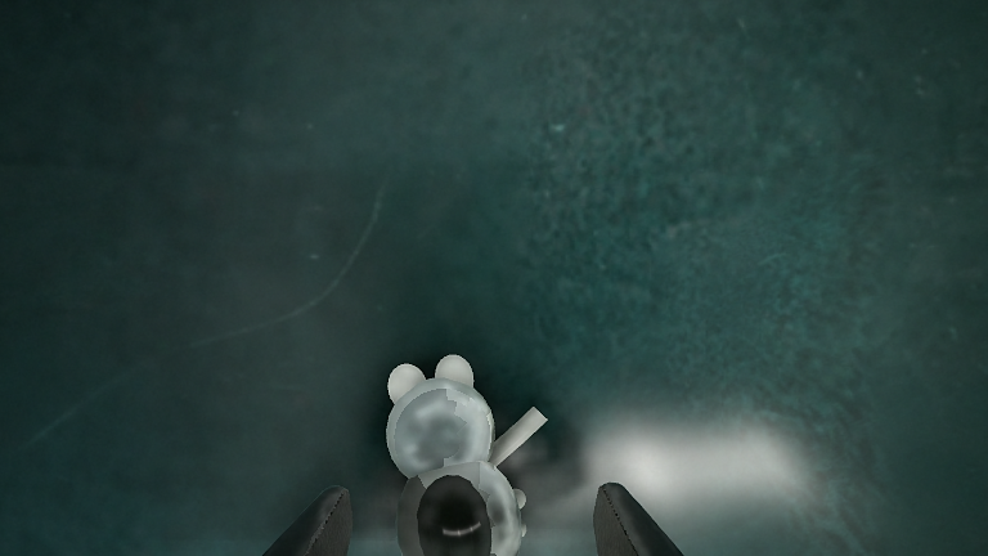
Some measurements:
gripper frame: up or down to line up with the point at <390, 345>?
up

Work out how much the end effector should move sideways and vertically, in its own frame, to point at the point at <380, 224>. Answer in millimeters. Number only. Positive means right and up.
[-22, 55]

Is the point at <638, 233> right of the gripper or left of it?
right

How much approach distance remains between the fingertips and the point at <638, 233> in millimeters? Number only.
28

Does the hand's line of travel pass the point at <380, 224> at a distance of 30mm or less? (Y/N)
N.

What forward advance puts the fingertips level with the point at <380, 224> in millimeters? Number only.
28

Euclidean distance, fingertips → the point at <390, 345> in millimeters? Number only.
40

